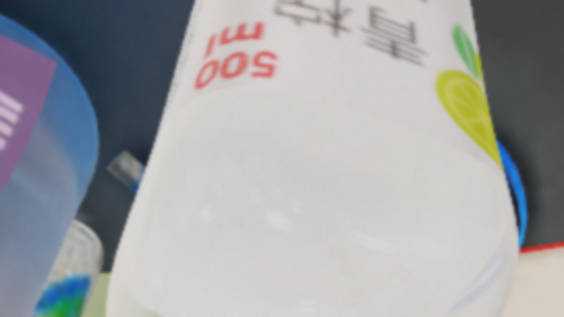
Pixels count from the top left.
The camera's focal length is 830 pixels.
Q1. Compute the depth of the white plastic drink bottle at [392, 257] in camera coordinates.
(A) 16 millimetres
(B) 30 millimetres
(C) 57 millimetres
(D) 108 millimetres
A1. (D)

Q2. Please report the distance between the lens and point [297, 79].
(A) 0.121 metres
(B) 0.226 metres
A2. (A)

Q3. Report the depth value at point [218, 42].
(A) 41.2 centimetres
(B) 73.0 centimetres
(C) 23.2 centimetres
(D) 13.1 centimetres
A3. (D)

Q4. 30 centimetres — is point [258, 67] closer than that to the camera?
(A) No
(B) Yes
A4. (B)

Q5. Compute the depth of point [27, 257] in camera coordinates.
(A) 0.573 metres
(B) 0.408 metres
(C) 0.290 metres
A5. (C)

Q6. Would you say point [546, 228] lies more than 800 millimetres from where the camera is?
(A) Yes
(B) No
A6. (B)

